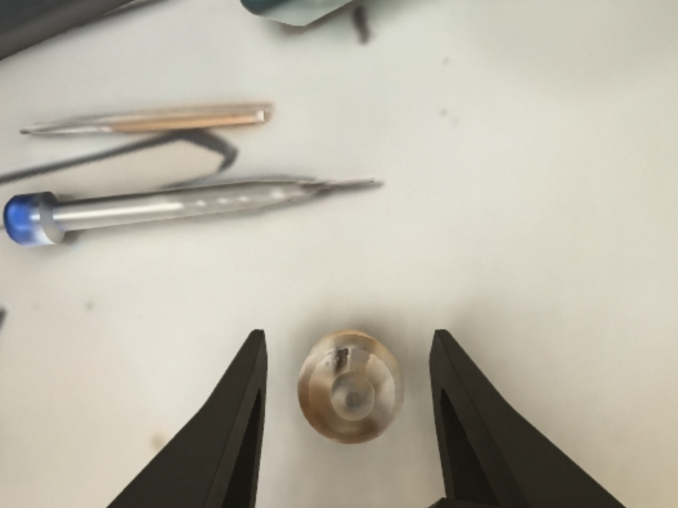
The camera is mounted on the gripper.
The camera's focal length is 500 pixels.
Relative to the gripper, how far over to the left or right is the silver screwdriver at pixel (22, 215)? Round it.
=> 0.10 m left.
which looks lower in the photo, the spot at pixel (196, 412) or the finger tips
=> The spot at pixel (196, 412).
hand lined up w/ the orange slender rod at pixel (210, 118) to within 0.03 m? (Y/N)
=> N.
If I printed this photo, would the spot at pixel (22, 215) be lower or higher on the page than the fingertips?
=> Higher.
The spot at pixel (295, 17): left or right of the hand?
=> Left.
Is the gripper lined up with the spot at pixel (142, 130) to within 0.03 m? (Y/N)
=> N.
